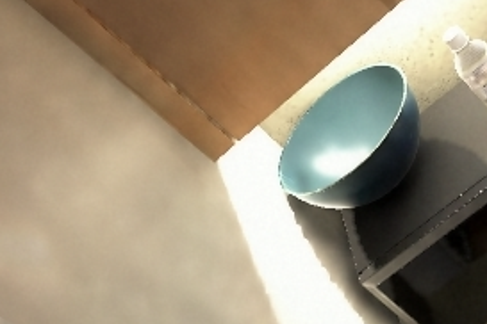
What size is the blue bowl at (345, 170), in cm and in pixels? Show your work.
Physical size: about 26.9 cm
Opposite edges: (299, 199), (411, 87)
Size in pixels = sqrt((411 - 299)^2 + (199 - 87)^2) = 158 px
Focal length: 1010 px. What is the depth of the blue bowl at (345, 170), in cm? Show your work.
Distance = focal length * physical size / size in pixels = 1010 * 26.9 / 158 = 172.0 cm
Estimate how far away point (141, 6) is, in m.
1.421
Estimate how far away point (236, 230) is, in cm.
148.5
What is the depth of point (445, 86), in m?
1.921
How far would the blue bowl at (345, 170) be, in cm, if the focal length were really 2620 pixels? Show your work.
Distance = focal length * physical size / size in pixels = 2620 * 26.9 / 158 = 446.1 cm
